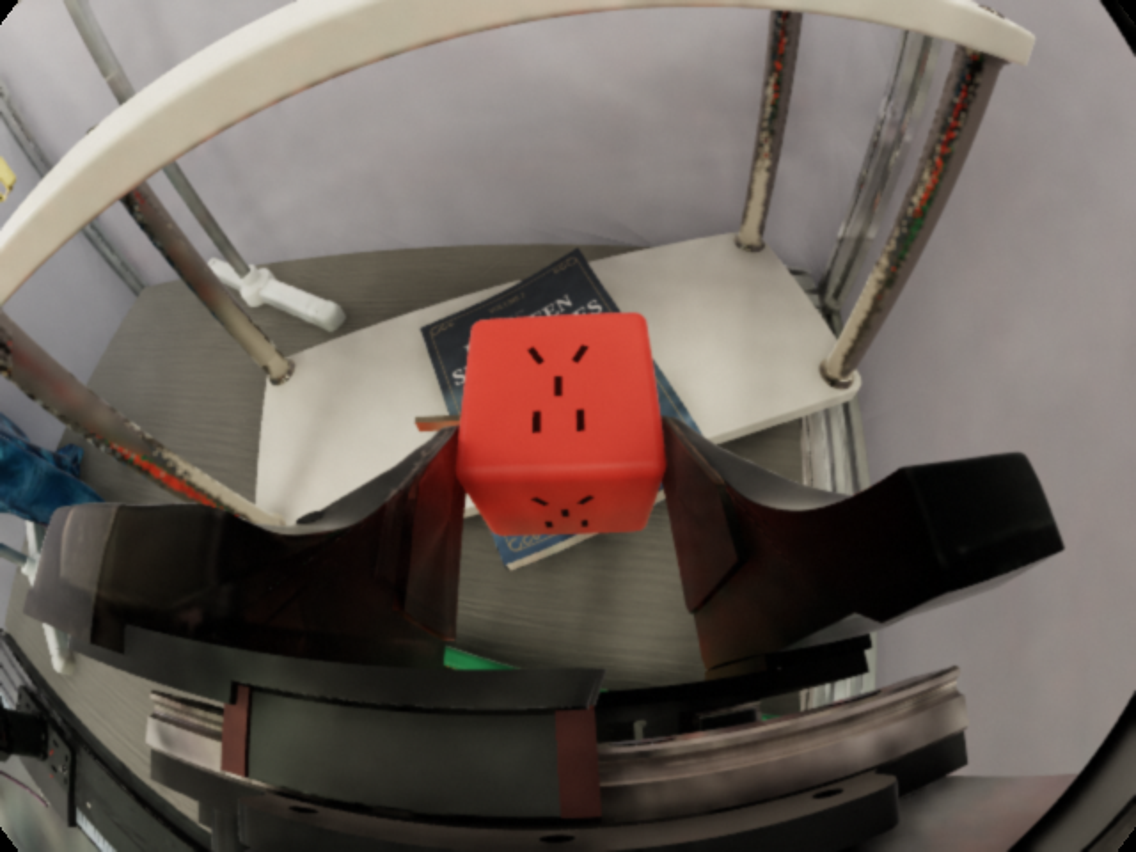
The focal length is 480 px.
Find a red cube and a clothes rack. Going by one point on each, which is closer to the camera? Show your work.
Red cube: at (579, 391), depth ≈ 14.2 cm
Clothes rack: at (302, 307), depth ≈ 50.7 cm
Comparison: 14.2 < 50.7
Closer: red cube
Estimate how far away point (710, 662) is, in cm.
10.5
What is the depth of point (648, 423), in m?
0.136
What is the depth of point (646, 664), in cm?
31.3
